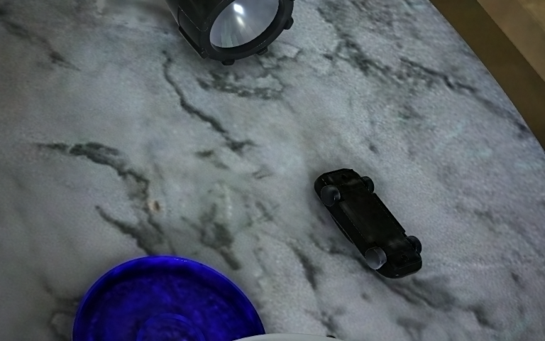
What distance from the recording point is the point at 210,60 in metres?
0.484

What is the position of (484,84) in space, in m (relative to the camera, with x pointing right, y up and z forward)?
(0.143, 0.058, 0.564)

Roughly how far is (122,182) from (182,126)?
5.4cm

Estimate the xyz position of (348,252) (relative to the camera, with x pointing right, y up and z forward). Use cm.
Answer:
(3.9, -4.3, 43.1)

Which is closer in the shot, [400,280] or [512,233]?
[400,280]

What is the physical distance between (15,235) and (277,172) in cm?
14.3

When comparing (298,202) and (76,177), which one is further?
(298,202)

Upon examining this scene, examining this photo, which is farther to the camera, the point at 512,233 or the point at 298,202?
the point at 512,233

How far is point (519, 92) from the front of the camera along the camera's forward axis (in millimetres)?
1823

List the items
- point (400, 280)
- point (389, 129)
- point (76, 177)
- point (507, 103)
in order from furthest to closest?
point (507, 103) > point (389, 129) > point (400, 280) > point (76, 177)

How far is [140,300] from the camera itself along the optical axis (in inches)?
14.50

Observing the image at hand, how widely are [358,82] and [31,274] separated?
0.802 ft

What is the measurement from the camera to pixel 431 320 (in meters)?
0.423

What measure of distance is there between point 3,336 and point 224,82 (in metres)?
0.198

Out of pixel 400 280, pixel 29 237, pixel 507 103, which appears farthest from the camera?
pixel 507 103

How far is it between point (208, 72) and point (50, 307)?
177 mm

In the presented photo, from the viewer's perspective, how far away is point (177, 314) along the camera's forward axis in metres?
0.370

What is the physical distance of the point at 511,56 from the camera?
1.897 metres

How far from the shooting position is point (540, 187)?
1.698ft

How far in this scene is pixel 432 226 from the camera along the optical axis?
464mm

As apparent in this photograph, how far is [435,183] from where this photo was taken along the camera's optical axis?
487mm

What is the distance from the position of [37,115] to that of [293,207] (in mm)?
139

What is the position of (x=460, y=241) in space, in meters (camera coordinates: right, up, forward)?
(0.105, -0.039, 0.465)
